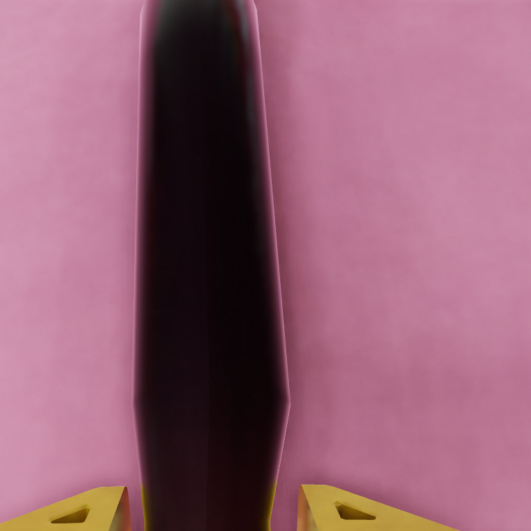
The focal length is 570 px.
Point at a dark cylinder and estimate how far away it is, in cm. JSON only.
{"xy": [211, 325], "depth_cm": 8.0}
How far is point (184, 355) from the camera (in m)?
0.08
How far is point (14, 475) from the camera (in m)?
0.11
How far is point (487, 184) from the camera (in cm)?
12.9
